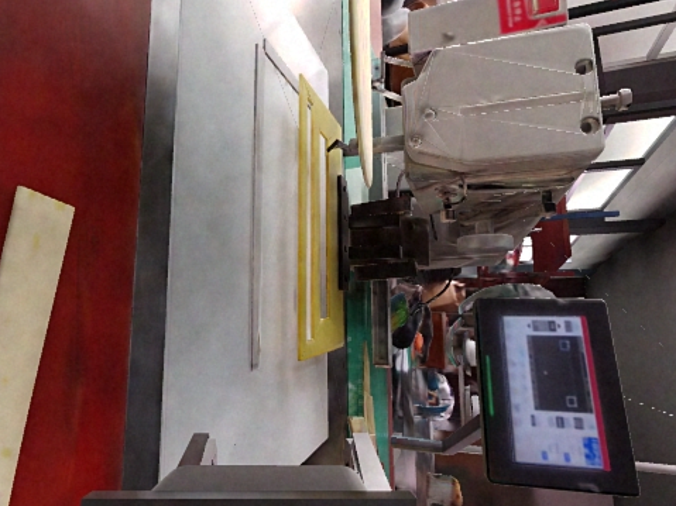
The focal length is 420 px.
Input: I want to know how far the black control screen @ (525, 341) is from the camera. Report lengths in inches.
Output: Seen from the camera, the black control screen @ (525, 341) lies at a depth of 20.6 inches.
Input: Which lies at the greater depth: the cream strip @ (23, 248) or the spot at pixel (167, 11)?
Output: Of the cream strip @ (23, 248) and the spot at pixel (167, 11), the more distant from the viewpoint is the spot at pixel (167, 11).
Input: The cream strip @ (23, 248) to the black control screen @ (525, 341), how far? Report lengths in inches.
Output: The vector from the cream strip @ (23, 248) to the black control screen @ (525, 341) has a length of 20.2 inches.
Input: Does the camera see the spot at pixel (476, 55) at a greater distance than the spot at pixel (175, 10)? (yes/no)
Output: yes
